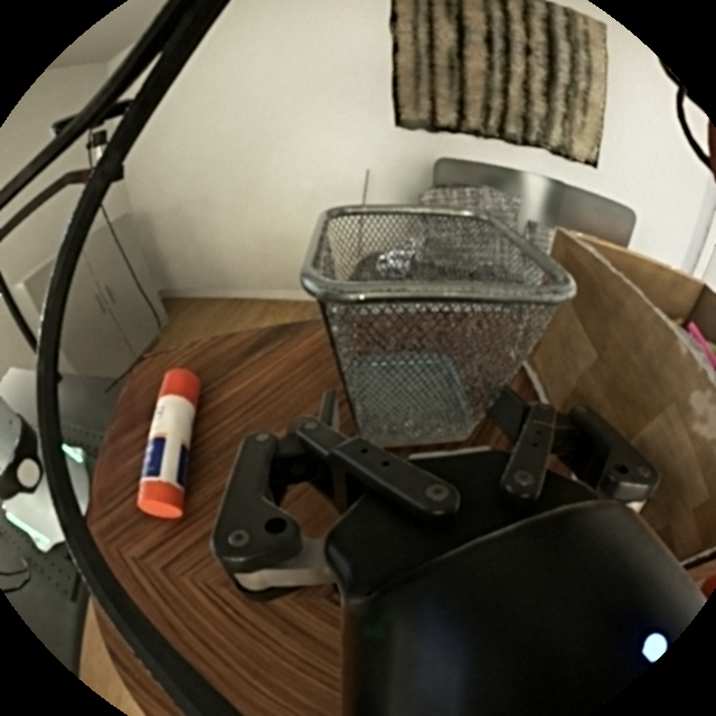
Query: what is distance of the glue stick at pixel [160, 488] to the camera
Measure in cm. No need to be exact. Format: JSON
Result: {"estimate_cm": 12}
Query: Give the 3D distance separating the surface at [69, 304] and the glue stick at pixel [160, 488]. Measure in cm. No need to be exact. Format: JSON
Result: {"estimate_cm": 189}
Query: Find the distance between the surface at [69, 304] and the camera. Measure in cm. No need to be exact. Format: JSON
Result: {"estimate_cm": 109}
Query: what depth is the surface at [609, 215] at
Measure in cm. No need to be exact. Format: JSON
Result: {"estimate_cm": 101}
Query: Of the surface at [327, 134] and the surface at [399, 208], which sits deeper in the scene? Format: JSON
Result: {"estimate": "surface at [327, 134]"}
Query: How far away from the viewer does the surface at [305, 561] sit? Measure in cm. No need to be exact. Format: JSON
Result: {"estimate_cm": 6}
